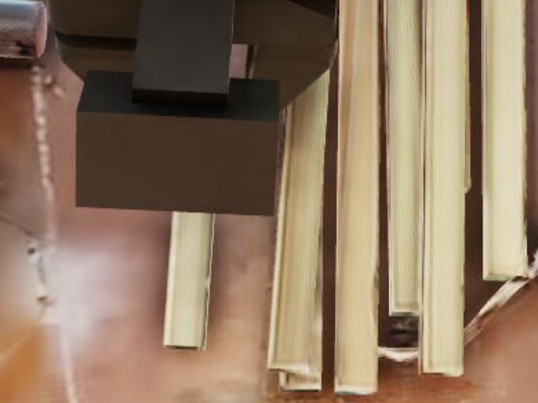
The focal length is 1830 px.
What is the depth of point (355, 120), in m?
0.54
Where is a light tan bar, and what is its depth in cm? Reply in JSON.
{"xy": [362, 51], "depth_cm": 54.7}
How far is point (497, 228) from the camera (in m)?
0.54
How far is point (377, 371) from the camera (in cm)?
53.0
